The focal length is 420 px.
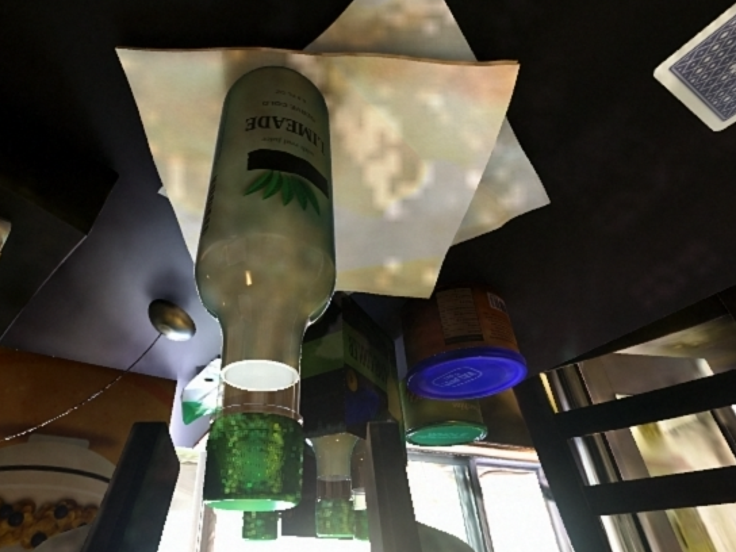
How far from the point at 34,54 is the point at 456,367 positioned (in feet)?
0.973

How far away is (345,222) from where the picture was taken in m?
0.248

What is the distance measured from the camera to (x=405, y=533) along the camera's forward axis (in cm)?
8.1

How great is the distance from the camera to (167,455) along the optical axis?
97mm

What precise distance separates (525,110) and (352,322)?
178 mm

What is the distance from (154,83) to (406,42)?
0.354 feet

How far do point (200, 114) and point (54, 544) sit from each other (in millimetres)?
174

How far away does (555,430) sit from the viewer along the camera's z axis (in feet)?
2.671

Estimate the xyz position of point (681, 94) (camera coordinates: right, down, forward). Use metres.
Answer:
(0.142, -0.083, 0.223)

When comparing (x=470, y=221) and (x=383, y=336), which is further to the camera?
(x=383, y=336)

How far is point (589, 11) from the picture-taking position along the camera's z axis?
0.189 meters

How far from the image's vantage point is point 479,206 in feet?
0.876

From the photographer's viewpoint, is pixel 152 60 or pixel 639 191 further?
pixel 639 191

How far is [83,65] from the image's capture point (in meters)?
0.175

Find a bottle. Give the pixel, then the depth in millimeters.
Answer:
[264,156], 141 millimeters

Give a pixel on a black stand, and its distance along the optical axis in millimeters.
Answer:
(18, 179), 177 millimeters

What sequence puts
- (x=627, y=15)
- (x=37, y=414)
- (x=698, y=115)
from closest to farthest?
(x=627, y=15), (x=698, y=115), (x=37, y=414)

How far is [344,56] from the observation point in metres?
0.178

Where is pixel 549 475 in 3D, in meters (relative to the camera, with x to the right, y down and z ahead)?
(0.325, 0.368, 0.800)
